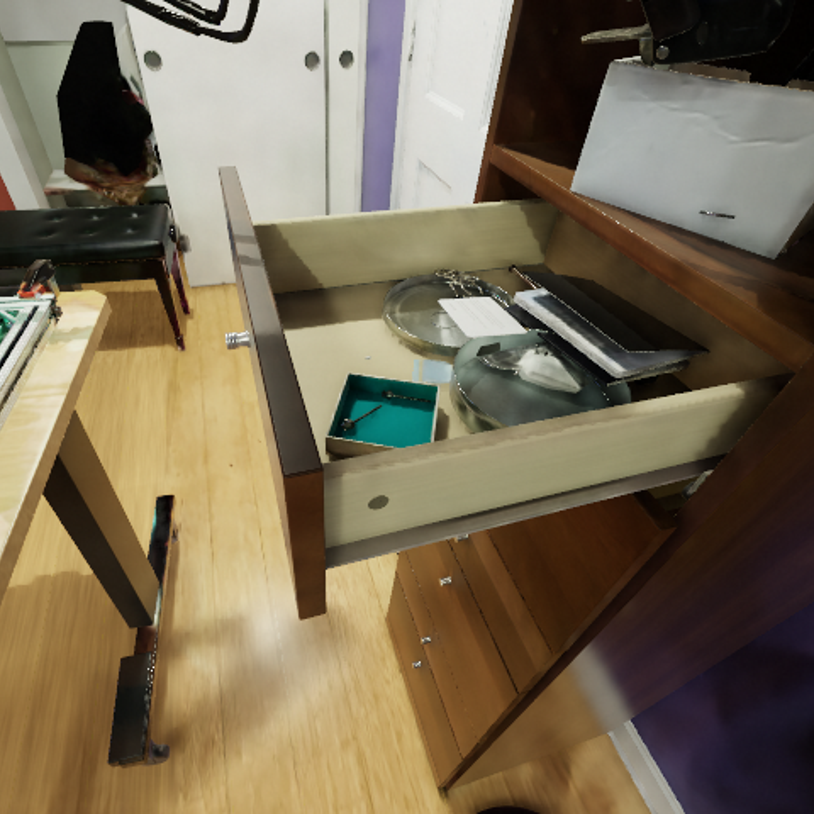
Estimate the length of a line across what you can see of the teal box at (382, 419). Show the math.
Real size: about 7.4 cm
Opposite edges: (334, 413), (435, 427)
Apparent size = sqrt((435 - 334)^2 + (427 - 413)^2) = 102 px
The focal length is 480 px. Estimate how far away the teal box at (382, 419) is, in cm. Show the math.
Depth = focal length * real size / apparent size = 480 * 7.4 / 102 = 34.8 cm
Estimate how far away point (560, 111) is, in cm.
45.7
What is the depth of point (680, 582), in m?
0.382
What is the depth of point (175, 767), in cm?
99.1
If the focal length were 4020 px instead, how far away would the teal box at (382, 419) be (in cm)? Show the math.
Depth = focal length * real size / apparent size = 4020 * 7.4 / 102 = 291.6 cm
